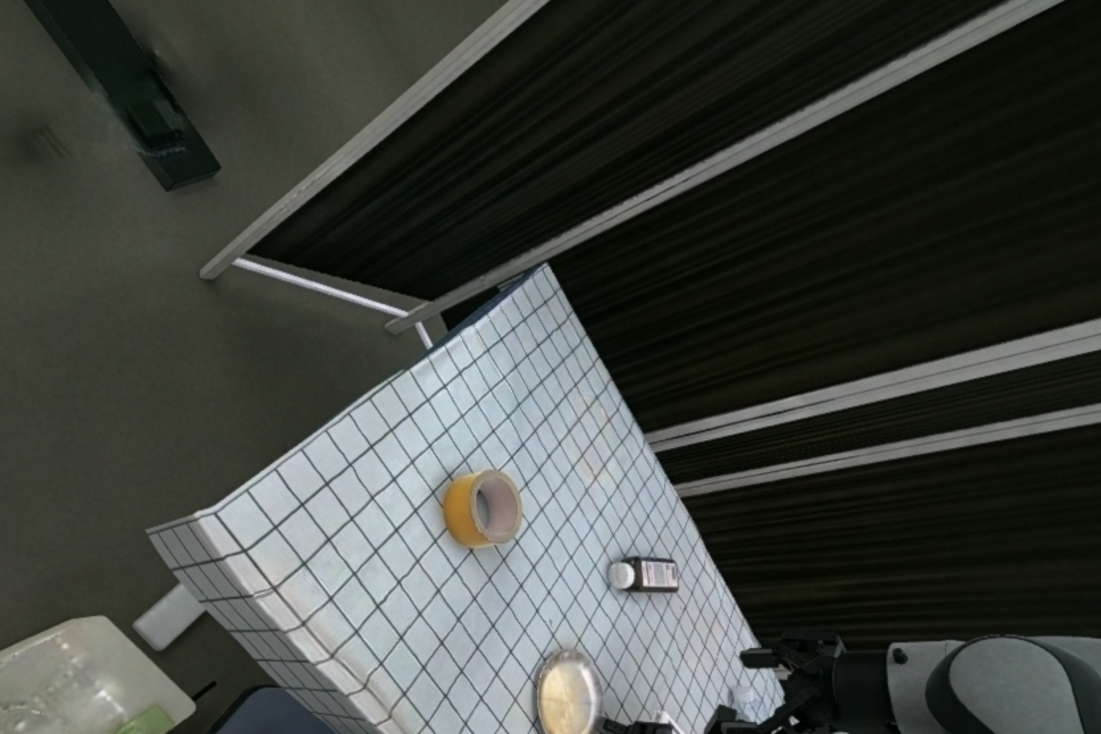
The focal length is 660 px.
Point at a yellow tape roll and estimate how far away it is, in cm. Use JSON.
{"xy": [499, 529], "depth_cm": 86.9}
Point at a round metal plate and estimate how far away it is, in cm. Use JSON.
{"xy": [574, 705], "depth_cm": 93.4}
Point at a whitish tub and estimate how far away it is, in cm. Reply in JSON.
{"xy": [88, 677], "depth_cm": 100.1}
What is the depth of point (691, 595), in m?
1.261
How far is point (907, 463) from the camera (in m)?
1.705
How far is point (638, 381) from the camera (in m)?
1.486
